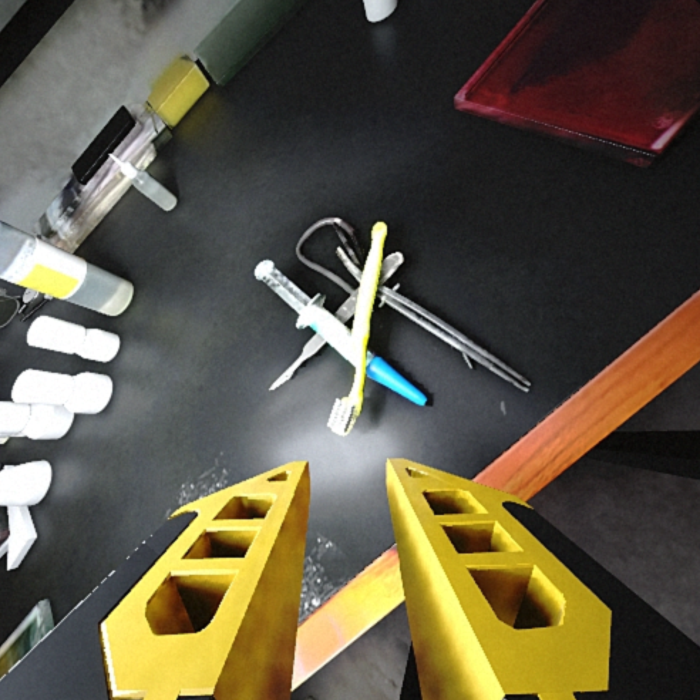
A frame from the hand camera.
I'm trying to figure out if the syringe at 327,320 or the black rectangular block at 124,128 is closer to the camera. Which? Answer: The syringe
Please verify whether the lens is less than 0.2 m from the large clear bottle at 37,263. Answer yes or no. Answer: No
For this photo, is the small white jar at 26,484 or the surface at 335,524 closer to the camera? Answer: The surface at 335,524
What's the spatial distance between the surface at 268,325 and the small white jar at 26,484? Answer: 0.284 m
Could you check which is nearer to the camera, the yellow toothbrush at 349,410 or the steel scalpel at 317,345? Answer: The yellow toothbrush
